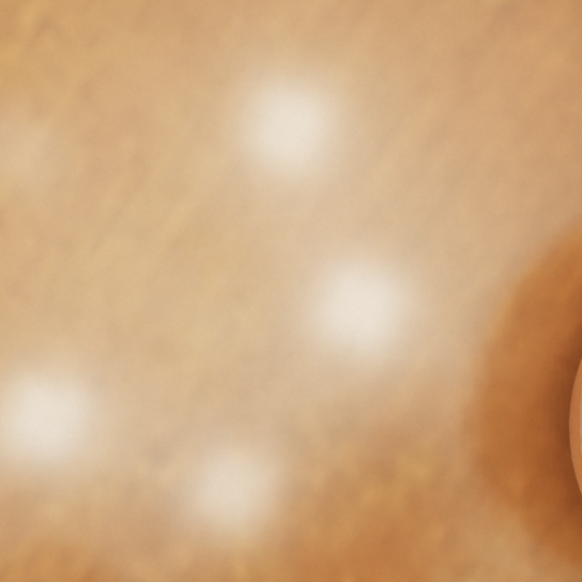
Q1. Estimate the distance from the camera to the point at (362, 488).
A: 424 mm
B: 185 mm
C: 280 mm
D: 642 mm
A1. B

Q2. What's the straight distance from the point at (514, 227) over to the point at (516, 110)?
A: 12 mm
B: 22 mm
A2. B

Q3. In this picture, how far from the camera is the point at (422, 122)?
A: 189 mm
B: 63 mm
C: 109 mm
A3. A

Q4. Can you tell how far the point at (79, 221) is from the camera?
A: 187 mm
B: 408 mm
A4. A

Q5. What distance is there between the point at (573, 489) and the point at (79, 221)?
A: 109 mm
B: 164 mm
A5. A

